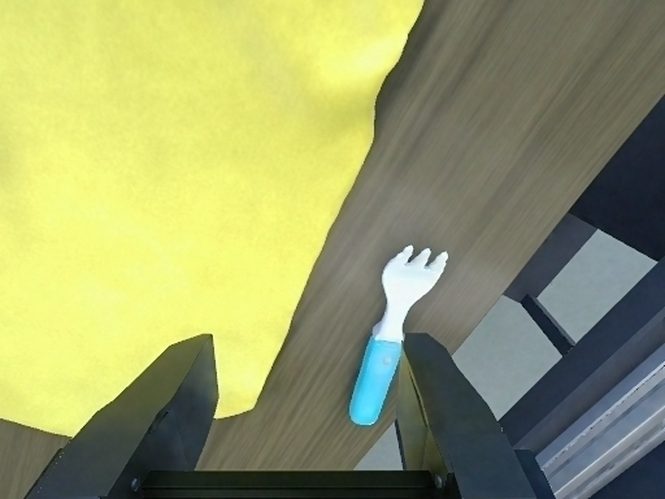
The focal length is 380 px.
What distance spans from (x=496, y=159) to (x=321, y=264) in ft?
0.253

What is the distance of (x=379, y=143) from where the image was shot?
5.23 inches

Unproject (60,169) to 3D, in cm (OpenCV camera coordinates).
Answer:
(-9.7, -2.8, 13.4)

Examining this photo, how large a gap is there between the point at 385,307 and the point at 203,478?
4.13 inches

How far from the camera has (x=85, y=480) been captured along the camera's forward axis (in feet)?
0.212

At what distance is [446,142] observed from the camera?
0.436 ft

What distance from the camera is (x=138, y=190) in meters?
0.137

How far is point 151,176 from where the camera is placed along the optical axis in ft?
0.443

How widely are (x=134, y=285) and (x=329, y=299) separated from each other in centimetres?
8.1

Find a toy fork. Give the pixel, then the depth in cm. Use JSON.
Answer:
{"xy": [372, 385], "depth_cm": 17.0}

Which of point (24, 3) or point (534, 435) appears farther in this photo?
point (534, 435)

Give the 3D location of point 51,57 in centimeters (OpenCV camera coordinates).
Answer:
(-8.8, -6.0, 11.8)

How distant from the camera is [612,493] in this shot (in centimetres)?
18.1

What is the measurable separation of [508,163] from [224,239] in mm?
110

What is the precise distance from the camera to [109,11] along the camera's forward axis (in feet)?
0.370

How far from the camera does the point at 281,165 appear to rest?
134 mm

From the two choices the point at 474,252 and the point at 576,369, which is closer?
the point at 474,252

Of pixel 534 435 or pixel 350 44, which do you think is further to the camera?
pixel 534 435
